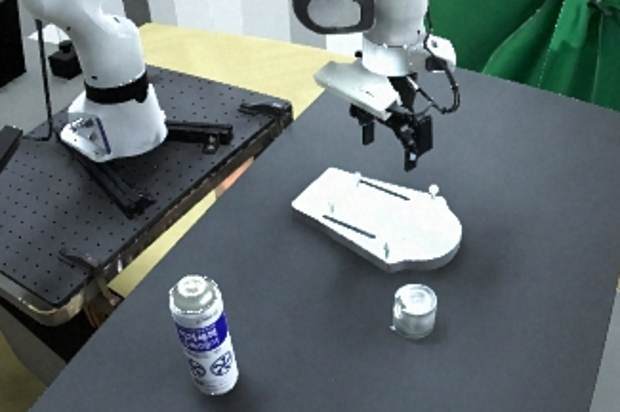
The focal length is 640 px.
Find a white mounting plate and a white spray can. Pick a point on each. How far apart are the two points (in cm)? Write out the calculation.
White mounting plate: at (365, 205), depth ≈ 104.9 cm
White spray can: at (195, 302), depth ≈ 70.6 cm
Offset across the image ≈ 26.2 cm
Depth offset = 104.9 − 70.6 = 34.3 cm
Total distance = √(offset across the image² + depth offset²) = √(26.2² + 34.3²) = 43.2 cm
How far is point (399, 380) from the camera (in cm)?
83.8
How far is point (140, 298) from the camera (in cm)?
94.9
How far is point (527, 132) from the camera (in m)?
1.235
